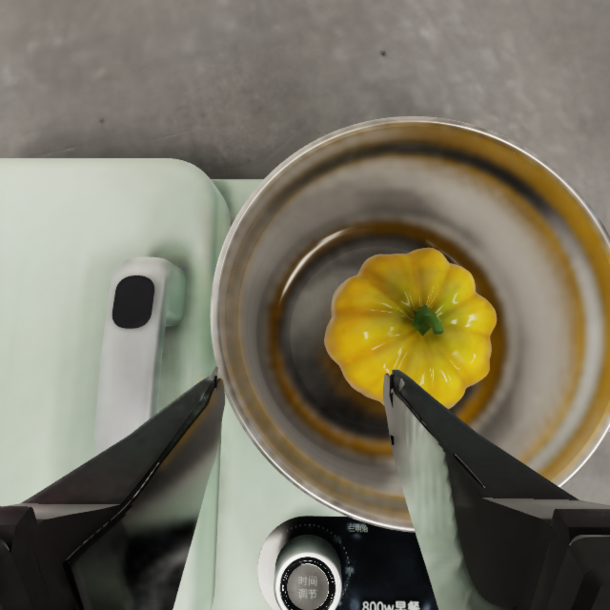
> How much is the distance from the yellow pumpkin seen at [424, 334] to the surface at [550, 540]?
My estimate is 14.6 cm.
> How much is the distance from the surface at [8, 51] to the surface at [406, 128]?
My estimate is 34.9 cm.
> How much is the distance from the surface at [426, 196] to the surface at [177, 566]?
My estimate is 20.0 cm.
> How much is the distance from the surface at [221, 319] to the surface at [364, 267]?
My estimate is 8.2 cm.
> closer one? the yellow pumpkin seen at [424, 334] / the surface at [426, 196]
The yellow pumpkin seen at [424, 334] is in front.
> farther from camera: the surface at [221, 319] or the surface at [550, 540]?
The surface at [221, 319] is farther.
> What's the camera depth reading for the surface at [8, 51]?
The depth is 35.2 cm.
